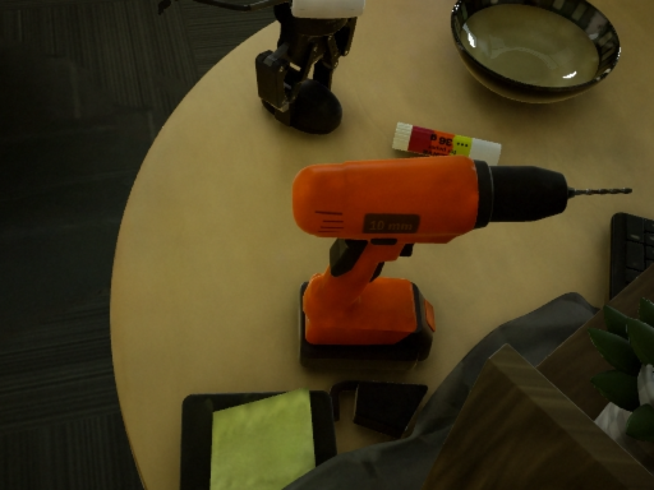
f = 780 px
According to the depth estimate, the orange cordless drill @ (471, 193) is 21 inches from the camera.
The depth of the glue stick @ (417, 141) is 33 inches.
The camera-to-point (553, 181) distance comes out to 22 inches.
